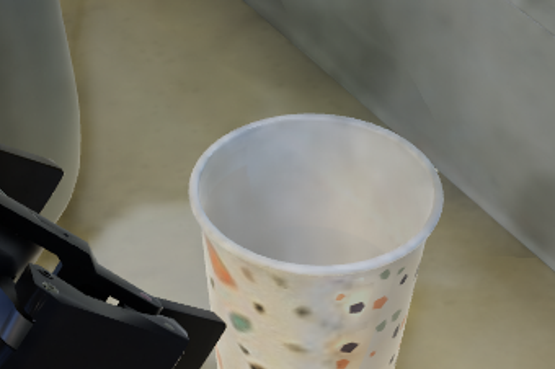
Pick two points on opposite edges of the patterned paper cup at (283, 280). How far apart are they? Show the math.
Real size ≈ 7.4 cm
Edges: (204, 258), (406, 316)
Size in pixels = √((406 - 204)² + (316 - 258)²) = 210 px
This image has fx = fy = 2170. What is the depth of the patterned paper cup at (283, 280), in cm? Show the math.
Depth = focal length × real size / size in pixels = 2170 × 7.4 / 210 = 76.5 cm
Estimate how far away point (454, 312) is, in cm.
86.5
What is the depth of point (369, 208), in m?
0.790
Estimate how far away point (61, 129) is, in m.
0.861
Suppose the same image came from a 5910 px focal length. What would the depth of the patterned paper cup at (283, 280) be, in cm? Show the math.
Depth = focal length × real size / size in pixels = 5910 × 7.4 / 210 = 208.3 cm
